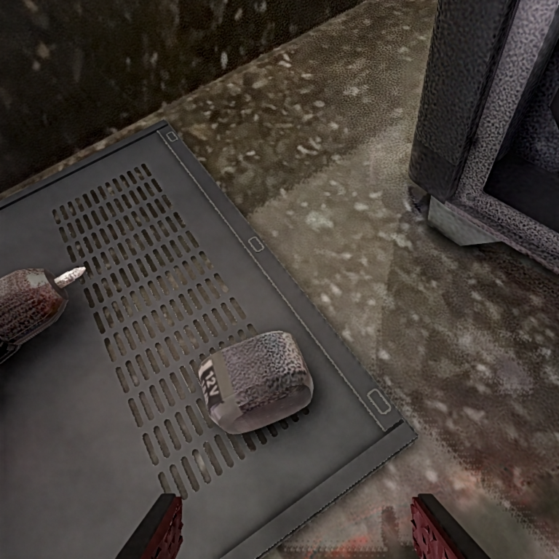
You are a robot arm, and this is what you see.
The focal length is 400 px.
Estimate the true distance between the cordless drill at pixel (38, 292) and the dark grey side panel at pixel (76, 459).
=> about 10.1 cm
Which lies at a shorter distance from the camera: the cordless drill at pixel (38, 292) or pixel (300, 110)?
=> the cordless drill at pixel (38, 292)
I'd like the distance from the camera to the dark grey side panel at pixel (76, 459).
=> about 22.6 cm
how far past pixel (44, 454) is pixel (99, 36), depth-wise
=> about 9.4 cm
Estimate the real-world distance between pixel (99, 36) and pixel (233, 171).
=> about 15.3 cm
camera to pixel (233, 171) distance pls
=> about 33.4 cm
